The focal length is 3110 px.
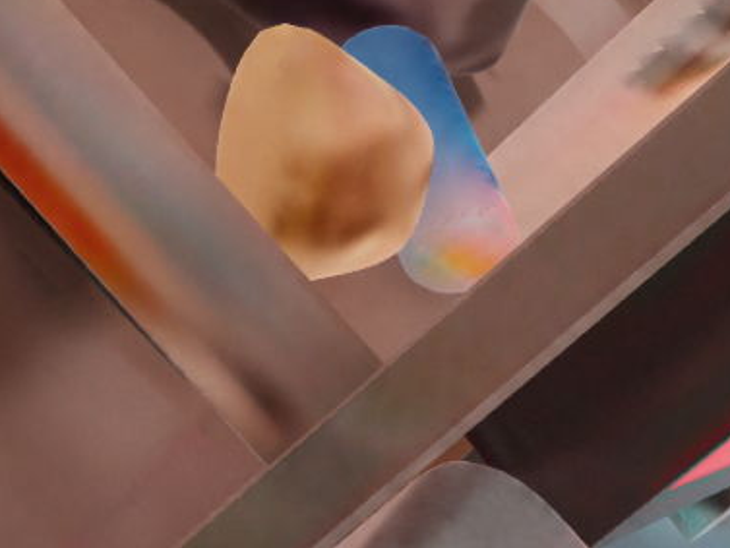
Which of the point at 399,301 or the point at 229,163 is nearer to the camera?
the point at 229,163

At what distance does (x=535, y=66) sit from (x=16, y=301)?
335 millimetres

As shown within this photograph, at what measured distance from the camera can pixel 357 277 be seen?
3.240 feet

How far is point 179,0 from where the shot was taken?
102.6 cm

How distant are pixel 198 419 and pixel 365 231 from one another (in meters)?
0.60

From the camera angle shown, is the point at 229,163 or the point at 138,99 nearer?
the point at 138,99

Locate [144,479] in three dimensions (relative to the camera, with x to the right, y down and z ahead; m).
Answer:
(-0.102, 0.094, 1.442)

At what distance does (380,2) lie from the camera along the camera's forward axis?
41.24 inches

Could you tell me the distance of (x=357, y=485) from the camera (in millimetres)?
858

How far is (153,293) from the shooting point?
866 mm

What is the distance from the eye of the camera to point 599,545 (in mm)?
1604

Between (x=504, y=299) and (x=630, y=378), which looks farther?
(x=630, y=378)

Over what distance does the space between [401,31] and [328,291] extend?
4.58 inches

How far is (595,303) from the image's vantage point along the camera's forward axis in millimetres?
823

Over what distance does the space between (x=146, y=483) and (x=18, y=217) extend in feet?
0.52

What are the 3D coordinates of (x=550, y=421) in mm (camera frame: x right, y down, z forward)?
(95, 75, 1582)

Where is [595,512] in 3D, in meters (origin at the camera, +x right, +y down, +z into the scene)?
(0.117, 0.121, 1.578)

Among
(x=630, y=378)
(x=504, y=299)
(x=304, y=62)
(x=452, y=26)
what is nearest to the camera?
(x=504, y=299)

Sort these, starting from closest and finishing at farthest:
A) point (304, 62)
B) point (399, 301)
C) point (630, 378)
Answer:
point (304, 62) < point (399, 301) < point (630, 378)

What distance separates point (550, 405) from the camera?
1581mm

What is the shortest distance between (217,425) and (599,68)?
0.50 metres

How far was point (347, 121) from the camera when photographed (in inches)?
35.89

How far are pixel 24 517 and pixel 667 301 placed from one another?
1.211 feet
